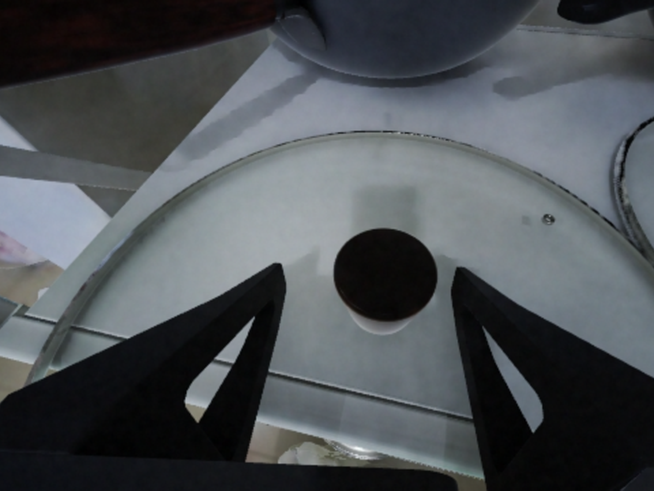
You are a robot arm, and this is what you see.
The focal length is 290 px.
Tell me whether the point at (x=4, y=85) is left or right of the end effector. The answer is left.
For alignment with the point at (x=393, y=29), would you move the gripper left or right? Right.
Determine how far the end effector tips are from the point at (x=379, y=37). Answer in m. About 0.193 metres from the point at (x=379, y=37).
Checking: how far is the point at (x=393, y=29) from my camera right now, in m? The camera is 0.208 metres from the point at (x=393, y=29).
